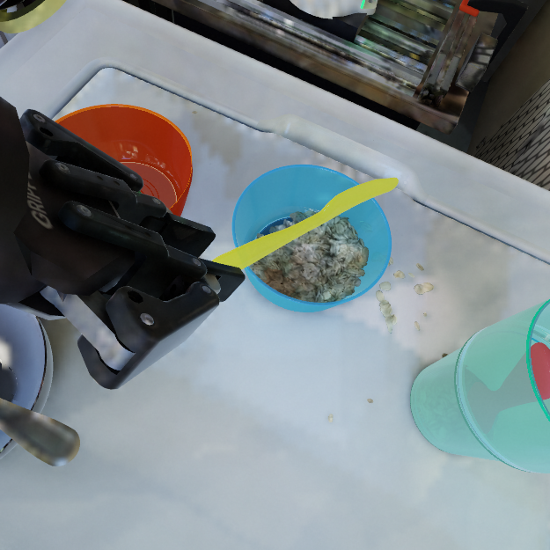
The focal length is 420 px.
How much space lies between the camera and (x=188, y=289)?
172 millimetres

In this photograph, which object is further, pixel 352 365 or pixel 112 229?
pixel 352 365

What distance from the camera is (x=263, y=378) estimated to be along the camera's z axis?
30.3cm

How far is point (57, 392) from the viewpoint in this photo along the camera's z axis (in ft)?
0.928

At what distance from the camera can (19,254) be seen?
0.390ft

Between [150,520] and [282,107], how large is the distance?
1.215 feet

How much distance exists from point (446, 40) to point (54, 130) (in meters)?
0.756

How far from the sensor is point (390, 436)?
0.983 feet

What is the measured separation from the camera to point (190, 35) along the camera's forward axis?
443 millimetres

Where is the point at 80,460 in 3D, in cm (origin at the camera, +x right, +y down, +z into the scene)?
(-12.5, 11.9, 26.9)

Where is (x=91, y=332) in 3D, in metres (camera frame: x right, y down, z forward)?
(-0.060, 0.018, 0.136)

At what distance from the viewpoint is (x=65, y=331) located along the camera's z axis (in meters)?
0.300

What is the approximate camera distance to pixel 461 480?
11.66 inches

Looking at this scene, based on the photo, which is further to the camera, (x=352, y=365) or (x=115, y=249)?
(x=352, y=365)

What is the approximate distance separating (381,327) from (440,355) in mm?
51

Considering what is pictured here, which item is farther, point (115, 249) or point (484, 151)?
point (484, 151)

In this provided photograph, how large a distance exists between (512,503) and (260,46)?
2.473 feet
